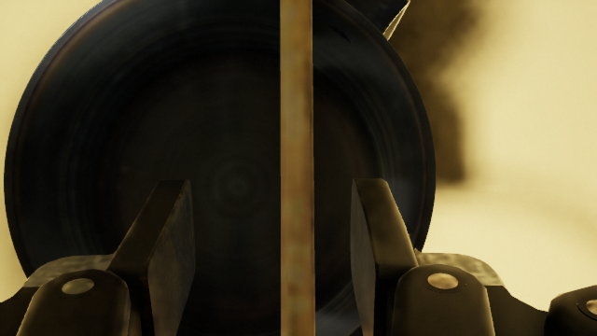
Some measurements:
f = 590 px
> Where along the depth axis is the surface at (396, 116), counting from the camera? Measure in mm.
165 mm
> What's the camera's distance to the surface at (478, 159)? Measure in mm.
199 mm
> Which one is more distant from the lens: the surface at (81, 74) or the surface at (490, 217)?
the surface at (490, 217)
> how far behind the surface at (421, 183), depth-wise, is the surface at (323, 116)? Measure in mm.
45 mm
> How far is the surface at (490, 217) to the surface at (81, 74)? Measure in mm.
135 mm
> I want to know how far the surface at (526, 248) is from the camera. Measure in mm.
195 mm
